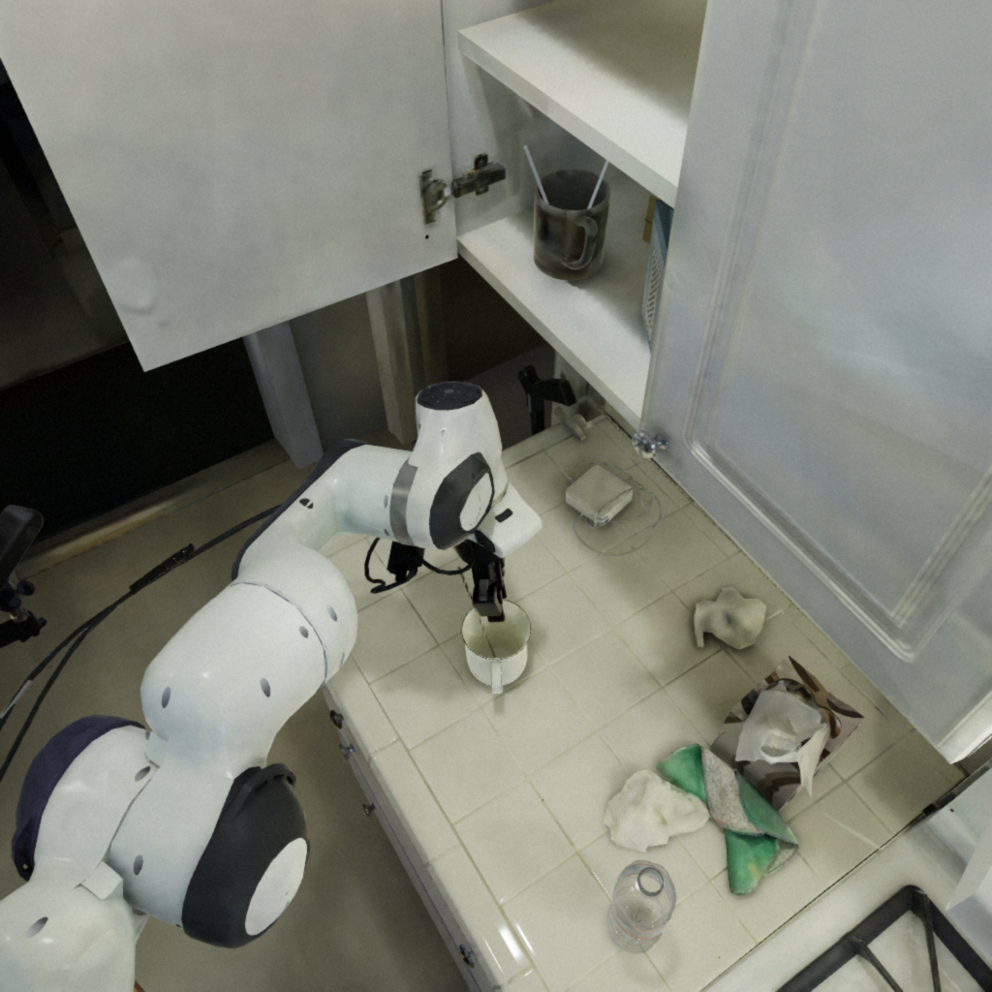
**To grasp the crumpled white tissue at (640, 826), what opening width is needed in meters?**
0.088

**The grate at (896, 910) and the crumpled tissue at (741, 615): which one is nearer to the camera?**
grate

